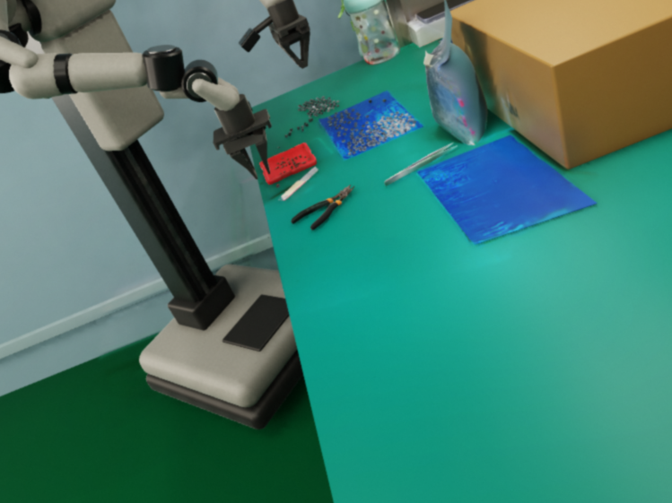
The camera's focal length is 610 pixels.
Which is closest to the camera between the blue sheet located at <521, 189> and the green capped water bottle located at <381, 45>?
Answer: the blue sheet
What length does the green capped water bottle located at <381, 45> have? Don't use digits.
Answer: one hundred twenty-five millimetres
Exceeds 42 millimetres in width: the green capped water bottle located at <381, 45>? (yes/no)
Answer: yes
